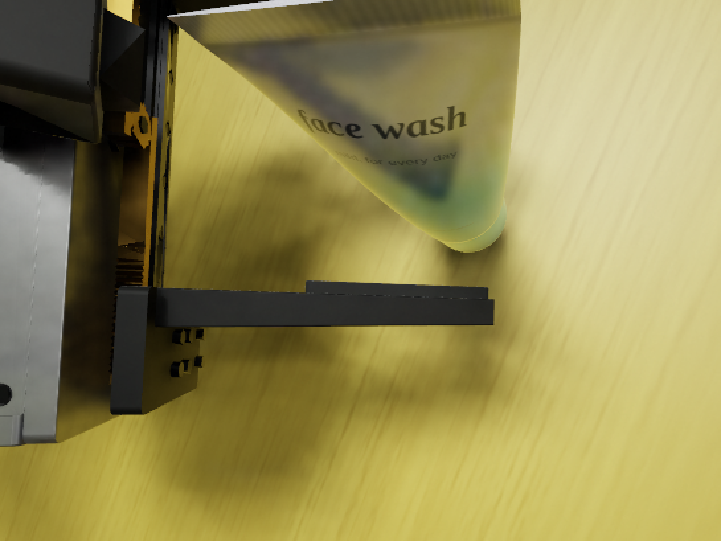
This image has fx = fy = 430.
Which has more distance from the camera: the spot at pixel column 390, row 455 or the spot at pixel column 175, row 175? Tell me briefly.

The spot at pixel column 175, row 175 is the farther one.

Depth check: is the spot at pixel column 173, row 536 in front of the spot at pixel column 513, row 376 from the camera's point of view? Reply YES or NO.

NO

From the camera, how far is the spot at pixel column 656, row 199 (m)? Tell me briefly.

Approximately 0.15 metres.

